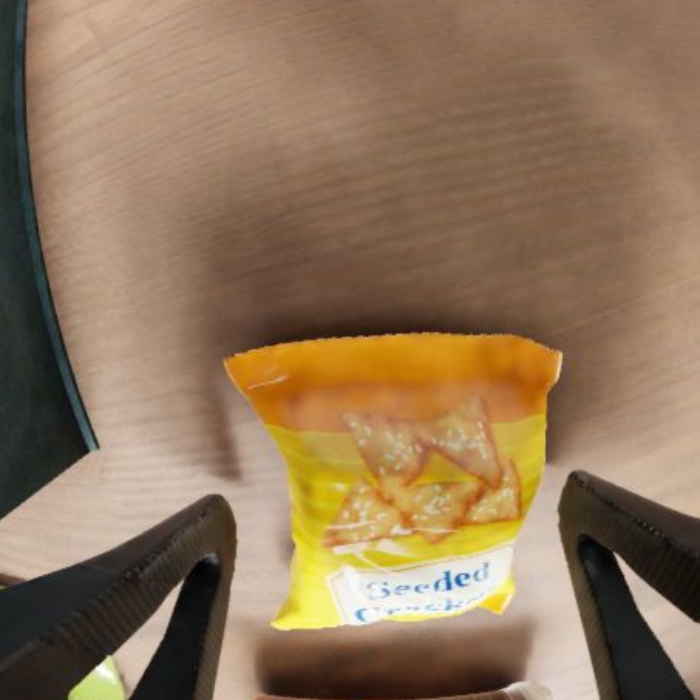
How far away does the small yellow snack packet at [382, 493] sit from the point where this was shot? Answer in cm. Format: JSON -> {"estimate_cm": 7.5}
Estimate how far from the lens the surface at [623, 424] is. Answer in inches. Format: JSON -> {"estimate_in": 3.8}
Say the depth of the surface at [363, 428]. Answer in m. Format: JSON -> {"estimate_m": 0.079}
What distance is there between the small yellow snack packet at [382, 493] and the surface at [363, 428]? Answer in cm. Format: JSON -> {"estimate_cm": 1.2}
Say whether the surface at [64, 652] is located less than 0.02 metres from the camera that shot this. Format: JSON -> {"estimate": false}
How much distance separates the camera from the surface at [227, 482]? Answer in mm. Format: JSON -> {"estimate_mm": 107}
